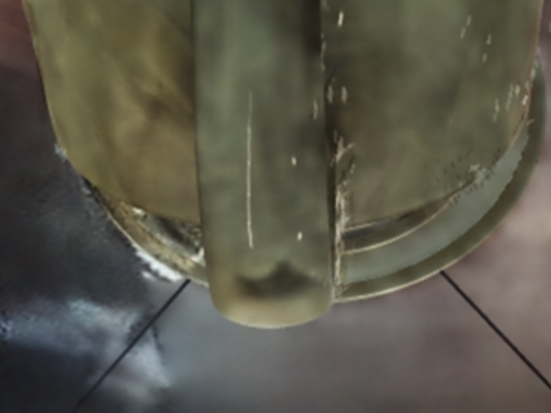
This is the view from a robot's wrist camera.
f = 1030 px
> Is it more than 20 centimetres from the camera to point x=487, y=309? Answer in JSON.
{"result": true}
> Estimate how far from the lens point x=404, y=375 is. Use centimetres. Answer in JSON.
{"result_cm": 31.2}
> Depth to point x=78, y=35, please. Use centimetres. Answer in JSON.
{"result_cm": 14.7}
> Please identify which of point x=256, y=50 and point x=498, y=340 is nearest the camera. Answer in JSON.
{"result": "point x=256, y=50"}
> How far would I have to move to get from point x=384, y=263 to point x=404, y=375 in a straight line (centimetres)? Answer in JSON.
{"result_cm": 4.4}
> In this picture, how far from the camera is point x=305, y=331 (centimetres)? Answer in JSON.
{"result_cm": 30.0}
> Give the depth of point x=384, y=263 relative to the camera. Use centimetres. Answer in JSON.
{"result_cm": 28.7}
